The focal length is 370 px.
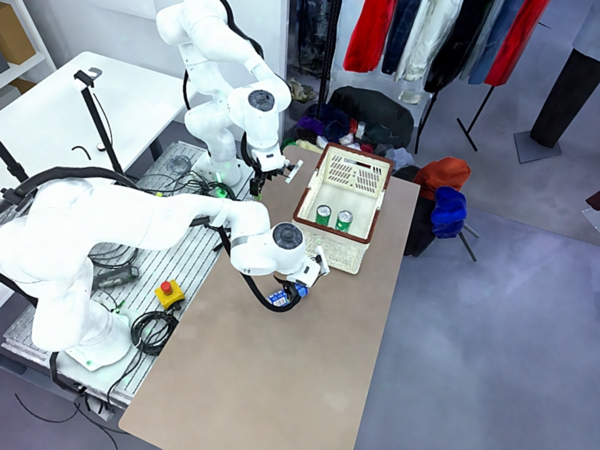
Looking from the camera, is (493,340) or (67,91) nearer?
(67,91)

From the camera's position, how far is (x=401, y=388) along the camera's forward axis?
6.376 feet

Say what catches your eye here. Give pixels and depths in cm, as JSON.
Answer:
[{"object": "emergency stop button", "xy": [168, 297], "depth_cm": 128.5}, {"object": "cream shopping basket", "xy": [325, 192], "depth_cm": 150.2}]

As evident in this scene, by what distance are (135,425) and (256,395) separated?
0.326m

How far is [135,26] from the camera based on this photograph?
2458 mm

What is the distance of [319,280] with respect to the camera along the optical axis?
4.191 feet

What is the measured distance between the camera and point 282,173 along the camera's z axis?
1.056m

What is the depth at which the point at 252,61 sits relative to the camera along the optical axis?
1.059 metres

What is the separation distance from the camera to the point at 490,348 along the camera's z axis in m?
2.100

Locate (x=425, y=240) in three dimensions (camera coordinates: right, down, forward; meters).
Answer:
(0.753, 0.093, 2.233)

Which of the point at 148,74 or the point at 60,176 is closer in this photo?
the point at 60,176

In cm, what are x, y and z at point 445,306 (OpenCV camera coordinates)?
(87.3, 48.6, 223.4)

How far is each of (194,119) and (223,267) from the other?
0.538m

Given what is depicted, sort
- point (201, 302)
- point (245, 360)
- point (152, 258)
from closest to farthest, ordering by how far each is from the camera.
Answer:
point (245, 360), point (201, 302), point (152, 258)

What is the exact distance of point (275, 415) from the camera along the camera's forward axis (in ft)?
3.364

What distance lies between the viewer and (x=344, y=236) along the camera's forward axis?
1.137m

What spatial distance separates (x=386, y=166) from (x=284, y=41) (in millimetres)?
1324

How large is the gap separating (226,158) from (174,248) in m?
0.419
